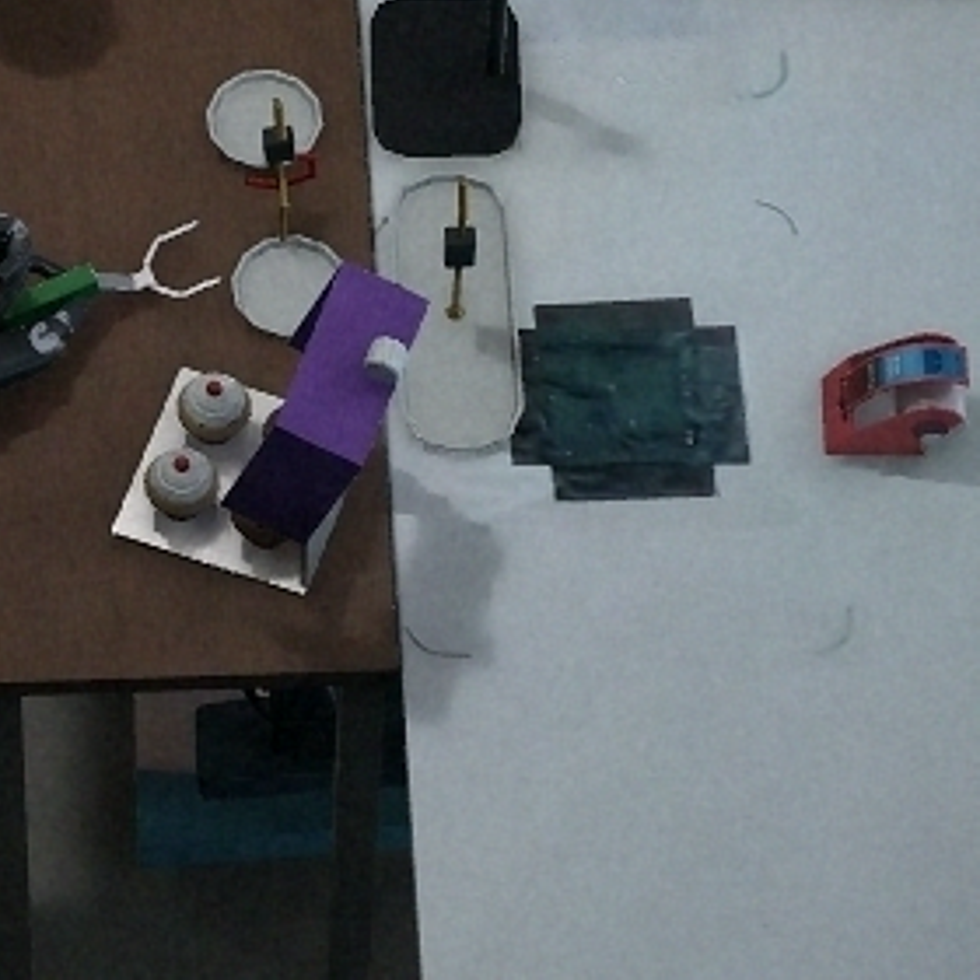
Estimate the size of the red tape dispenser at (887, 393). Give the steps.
True span ≈ 9.7 cm
Edges: (823, 393), (965, 393)
Span in the image = 965 − 823 = 142 px
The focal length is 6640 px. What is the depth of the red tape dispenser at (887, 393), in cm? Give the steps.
Depth = focal length × true span / span in the image = 6640 × 9.7 / 142 = 453.6 cm
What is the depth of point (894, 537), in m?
4.278
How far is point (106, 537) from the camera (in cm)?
430.0
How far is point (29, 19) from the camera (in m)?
4.508
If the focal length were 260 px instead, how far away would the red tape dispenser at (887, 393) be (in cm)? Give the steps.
Depth = focal length × true span / span in the image = 260 × 9.7 / 142 = 17.8 cm
